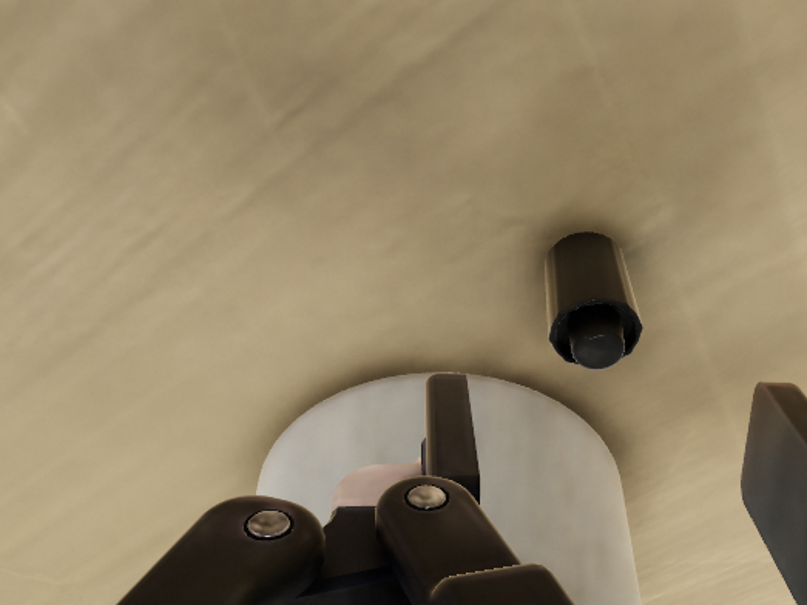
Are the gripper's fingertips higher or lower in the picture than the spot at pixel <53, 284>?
In the picture, the gripper's fingertips appear lower than the spot at pixel <53, 284>.
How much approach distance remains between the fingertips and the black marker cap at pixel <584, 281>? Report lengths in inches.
Something like 1.2 inches.
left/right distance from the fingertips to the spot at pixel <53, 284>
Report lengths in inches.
Roughly 4.3 inches left.
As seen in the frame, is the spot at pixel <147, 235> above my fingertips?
Yes.
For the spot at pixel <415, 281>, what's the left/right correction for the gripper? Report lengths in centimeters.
It's 3.2 centimeters left.
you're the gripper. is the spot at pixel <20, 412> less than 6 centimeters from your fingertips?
no
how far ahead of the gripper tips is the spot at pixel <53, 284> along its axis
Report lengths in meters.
About 0.053 meters, forward only.
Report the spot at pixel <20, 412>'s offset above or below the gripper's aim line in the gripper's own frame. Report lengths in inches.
Move the gripper 1.1 inches down.
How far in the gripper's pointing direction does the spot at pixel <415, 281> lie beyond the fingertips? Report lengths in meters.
0.052 meters or so.
